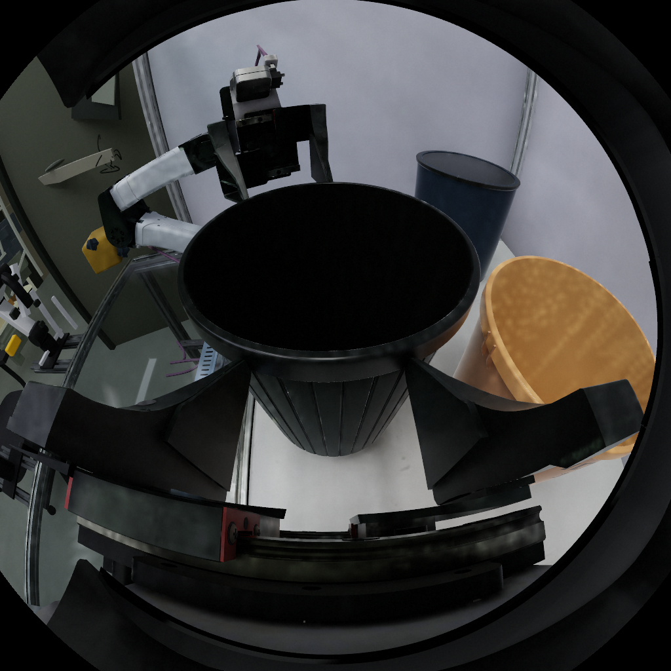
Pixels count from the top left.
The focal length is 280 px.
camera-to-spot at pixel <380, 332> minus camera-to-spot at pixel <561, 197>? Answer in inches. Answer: Approx. -3.8 in
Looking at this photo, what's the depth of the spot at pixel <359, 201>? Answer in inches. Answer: Approx. 11.5 in
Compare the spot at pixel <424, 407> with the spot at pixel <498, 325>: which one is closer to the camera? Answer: The spot at pixel <424, 407>
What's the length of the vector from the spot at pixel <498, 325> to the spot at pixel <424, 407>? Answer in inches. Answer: Approx. 11.8 in
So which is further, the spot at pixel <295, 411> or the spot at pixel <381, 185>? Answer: The spot at pixel <381, 185>
